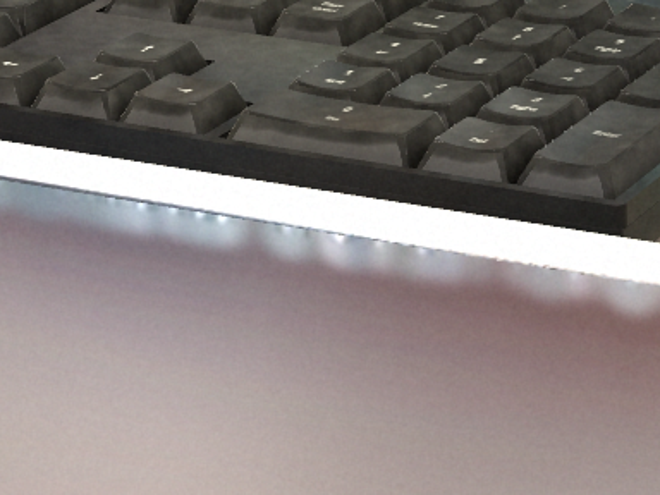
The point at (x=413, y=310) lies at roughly 51 cm from the camera.
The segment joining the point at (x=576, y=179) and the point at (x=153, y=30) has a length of 12 cm.
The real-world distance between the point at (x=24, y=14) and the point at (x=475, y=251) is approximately 18 cm.
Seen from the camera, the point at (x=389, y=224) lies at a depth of 52 cm.
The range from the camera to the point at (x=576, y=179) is 56 cm.
